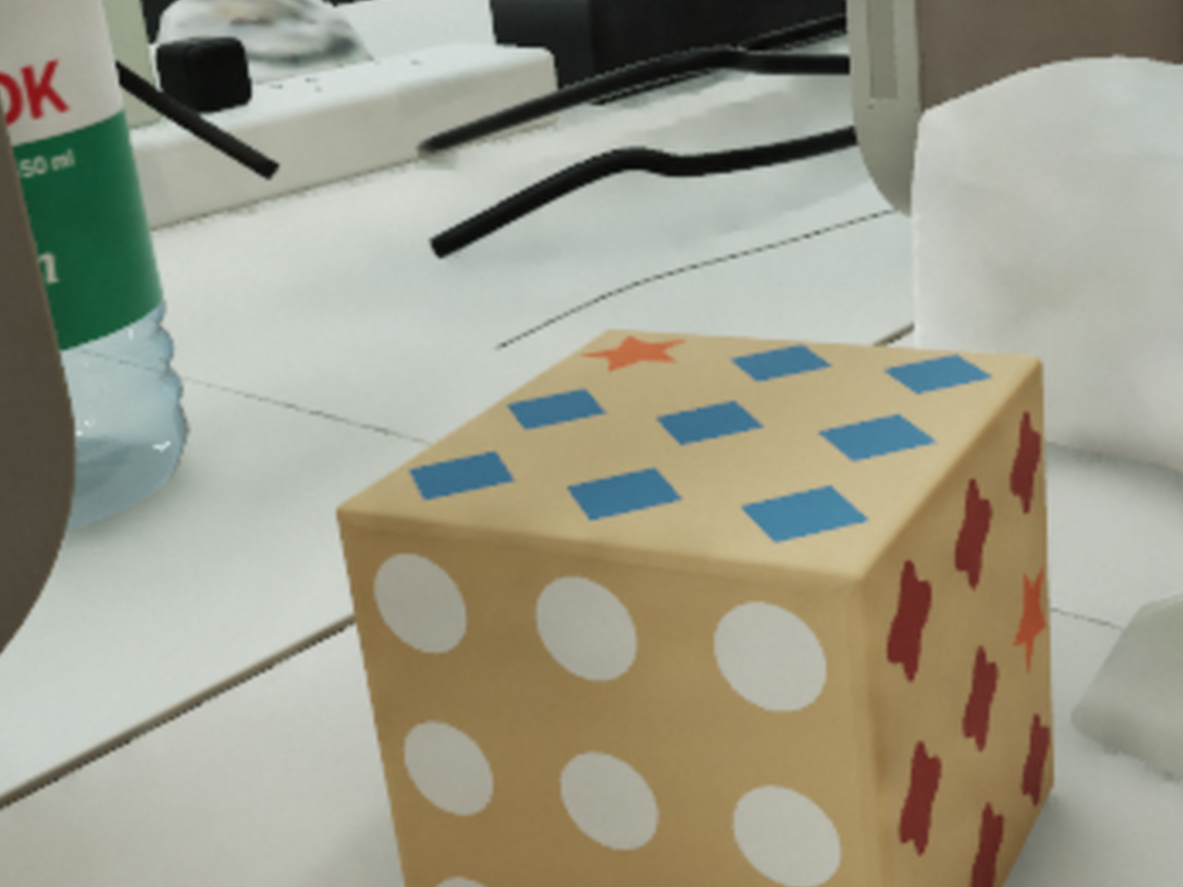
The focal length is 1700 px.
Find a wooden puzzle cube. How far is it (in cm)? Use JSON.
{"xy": [589, 610], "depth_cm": 15.7}
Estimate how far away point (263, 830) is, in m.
0.216
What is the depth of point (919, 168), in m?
0.337
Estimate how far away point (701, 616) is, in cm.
15.1
